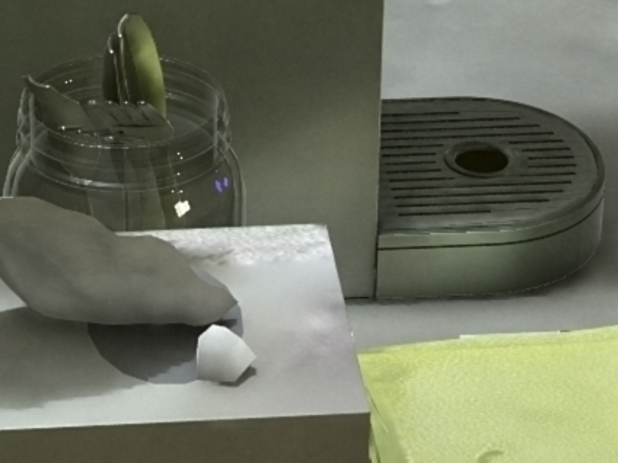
Prompt: Depth to the spot at pixel (83, 302), please.
Response: 97.0 cm

Prompt: is the tissue near (76, 274) more distant from the lens than the spot at pixel (182, 42)
Response: No

Prompt: Quick one: depth of the spot at pixel (233, 258)?
Response: 101.2 cm

Prompt: What is the depth value of the spot at pixel (503, 325)?
Response: 122.3 cm

